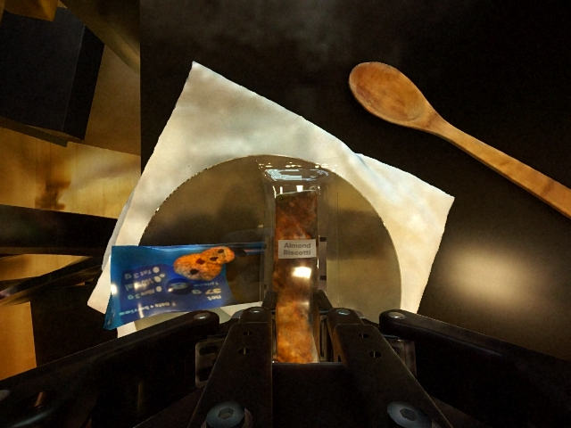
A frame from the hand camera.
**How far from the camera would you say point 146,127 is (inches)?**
Somewhere near 8.8 inches.

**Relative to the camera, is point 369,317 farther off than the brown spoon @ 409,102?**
No

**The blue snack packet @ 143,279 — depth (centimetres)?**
It's roughly 13.5 centimetres from the lens.

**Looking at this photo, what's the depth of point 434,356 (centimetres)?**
I'd say 7.4 centimetres.

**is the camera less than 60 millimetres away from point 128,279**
No

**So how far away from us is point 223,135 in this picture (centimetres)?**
About 20.6 centimetres.

